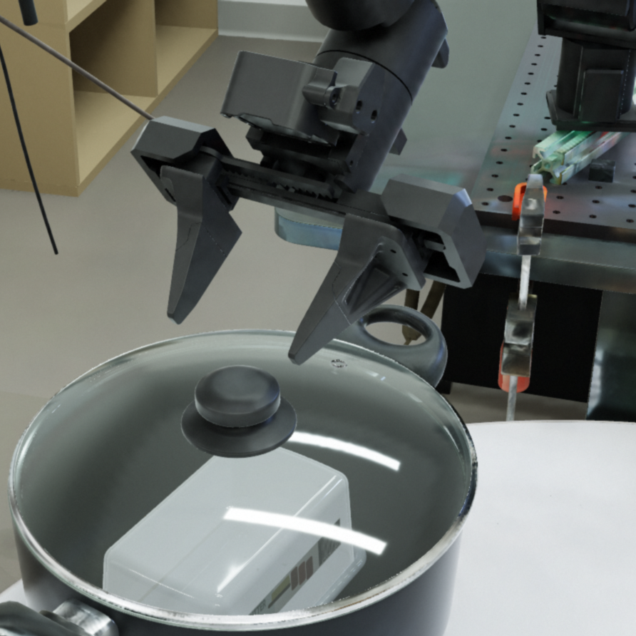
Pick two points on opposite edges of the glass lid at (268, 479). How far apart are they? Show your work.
Actual size ~ 24.4 cm
Opposite edges: (8, 479), (478, 479)
Size in the image = 478 - 8 = 470 px
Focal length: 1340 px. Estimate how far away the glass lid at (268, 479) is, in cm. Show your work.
Distance from the camera = focal length * actual size / size in the image = 1340 * 24.4 / 470 = 69.6 cm
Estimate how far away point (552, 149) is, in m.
1.01
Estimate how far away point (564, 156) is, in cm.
98.8
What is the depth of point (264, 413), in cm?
67.8
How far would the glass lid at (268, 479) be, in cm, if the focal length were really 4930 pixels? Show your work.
Distance from the camera = focal length * actual size / size in the image = 4930 * 24.4 / 470 = 255.9 cm
